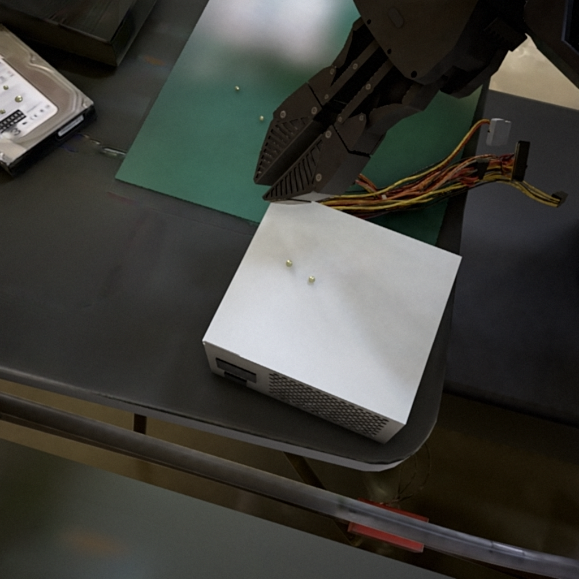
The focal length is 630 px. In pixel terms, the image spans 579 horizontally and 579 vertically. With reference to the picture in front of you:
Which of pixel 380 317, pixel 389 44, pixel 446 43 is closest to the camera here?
pixel 446 43

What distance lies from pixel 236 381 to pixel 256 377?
0.034 m

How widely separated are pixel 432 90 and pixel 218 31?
1.155 ft

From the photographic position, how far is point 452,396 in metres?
0.926

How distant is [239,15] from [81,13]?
0.526ft

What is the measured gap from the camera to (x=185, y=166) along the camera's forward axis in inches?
22.80

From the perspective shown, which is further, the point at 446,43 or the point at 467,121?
the point at 467,121

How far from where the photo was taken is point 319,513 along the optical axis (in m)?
0.901

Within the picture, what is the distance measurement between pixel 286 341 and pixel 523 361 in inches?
23.98

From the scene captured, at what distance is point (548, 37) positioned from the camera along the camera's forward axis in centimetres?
30.1

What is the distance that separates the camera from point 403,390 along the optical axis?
42.4 centimetres

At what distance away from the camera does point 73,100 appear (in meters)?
0.577

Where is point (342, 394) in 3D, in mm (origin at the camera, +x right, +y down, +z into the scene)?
(36, 71, 422)

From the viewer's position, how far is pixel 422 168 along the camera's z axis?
0.588 metres

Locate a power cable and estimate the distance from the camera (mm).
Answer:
(493, 138), 555 mm

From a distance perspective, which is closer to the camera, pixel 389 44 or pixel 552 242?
pixel 389 44

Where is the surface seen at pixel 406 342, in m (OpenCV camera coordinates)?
(0.082, 0.037, 0.438)

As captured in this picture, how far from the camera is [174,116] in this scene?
1.972ft
